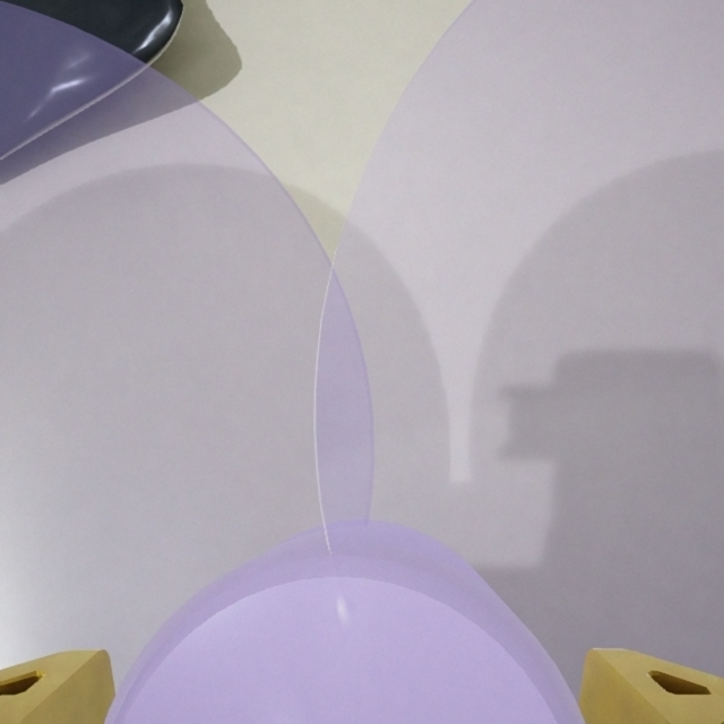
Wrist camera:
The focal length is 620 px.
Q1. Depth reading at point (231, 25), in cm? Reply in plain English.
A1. 23 cm.

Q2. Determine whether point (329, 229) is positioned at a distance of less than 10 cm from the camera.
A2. No.

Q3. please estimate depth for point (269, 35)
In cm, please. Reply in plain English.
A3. Its depth is about 23 cm.

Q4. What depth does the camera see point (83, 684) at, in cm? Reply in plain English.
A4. I'd estimate 8 cm.

